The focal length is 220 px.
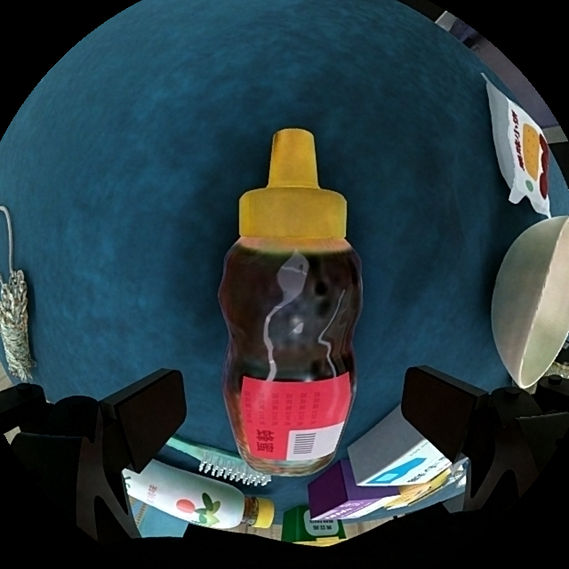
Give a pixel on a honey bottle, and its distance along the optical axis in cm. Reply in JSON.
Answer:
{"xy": [276, 404], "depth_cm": 7.2}

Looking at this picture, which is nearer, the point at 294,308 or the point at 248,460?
the point at 294,308

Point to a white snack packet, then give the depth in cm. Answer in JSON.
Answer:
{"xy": [516, 196], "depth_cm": 7.4}

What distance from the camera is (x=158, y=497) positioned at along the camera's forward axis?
0.111 meters

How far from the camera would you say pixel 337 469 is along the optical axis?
0.477 feet

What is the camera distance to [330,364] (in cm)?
7.1

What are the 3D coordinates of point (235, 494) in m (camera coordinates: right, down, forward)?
(-0.050, 0.214, 0.146)

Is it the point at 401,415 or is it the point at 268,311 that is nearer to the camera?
the point at 268,311

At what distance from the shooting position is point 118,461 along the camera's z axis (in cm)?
2.9

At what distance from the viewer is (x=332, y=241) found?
0.065 meters

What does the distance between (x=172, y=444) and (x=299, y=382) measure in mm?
166

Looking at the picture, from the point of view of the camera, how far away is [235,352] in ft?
0.248

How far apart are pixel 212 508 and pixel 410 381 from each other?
217 millimetres

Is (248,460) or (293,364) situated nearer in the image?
(293,364)

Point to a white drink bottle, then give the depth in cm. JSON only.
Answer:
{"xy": [187, 490], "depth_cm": 12.9}

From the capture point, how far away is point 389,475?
10.6cm

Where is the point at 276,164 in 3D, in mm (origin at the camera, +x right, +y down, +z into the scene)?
(-3, -40, 67)

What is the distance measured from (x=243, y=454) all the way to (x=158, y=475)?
144 mm

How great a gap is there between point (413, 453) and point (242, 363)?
0.137 m

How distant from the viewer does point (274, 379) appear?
70 millimetres
